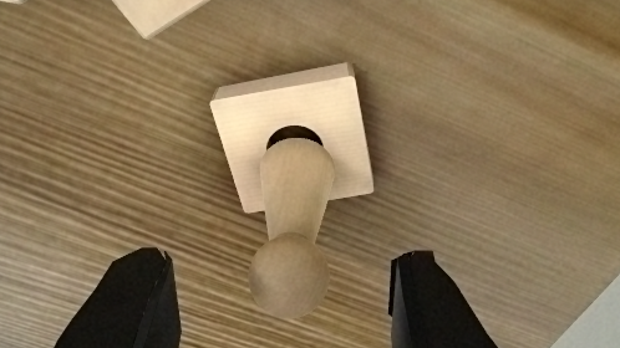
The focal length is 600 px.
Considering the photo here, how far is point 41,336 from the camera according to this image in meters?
0.254

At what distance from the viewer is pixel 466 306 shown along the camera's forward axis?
12.3cm

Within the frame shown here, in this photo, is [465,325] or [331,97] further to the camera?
[331,97]

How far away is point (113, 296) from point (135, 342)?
0.56 inches

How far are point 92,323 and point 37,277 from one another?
0.134 metres

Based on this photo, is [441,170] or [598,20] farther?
[441,170]

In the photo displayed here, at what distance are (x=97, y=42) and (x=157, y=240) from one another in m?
0.078

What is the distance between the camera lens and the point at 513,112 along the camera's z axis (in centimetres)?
19.2

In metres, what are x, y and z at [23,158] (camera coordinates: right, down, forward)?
(-0.099, -0.005, 0.206)

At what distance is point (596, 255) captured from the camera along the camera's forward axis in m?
0.223

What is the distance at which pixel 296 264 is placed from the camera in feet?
0.468

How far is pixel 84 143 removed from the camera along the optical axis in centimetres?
20.2

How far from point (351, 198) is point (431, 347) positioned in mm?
102

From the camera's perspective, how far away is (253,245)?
0.737 feet

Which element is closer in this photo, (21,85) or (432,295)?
(432,295)

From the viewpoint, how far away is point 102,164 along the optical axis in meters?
0.207

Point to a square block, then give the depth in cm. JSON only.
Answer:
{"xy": [240, 137], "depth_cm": 18.8}

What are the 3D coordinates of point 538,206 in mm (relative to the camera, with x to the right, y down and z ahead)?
(81, 12, 212)
